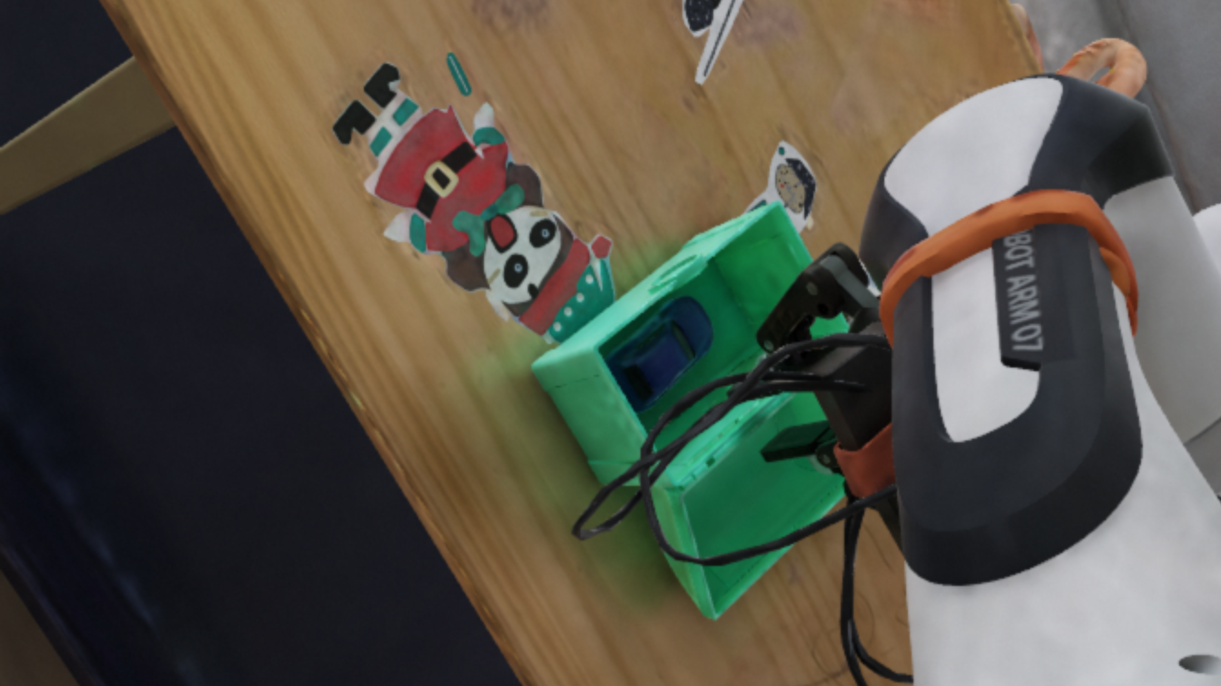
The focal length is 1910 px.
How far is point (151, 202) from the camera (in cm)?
133.2
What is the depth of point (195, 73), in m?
0.810
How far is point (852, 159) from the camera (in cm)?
104.0
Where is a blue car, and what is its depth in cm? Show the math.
Location: (650, 370)
Edges: (639, 327), (682, 374)
Size in the image = sqrt((682 - 639)^2 + (374 - 327)^2) = 64 px
Real size: about 3.1 cm
Distance = focal length * real size / size in the image = 1910 * 3.1 / 64 = 92.5 cm
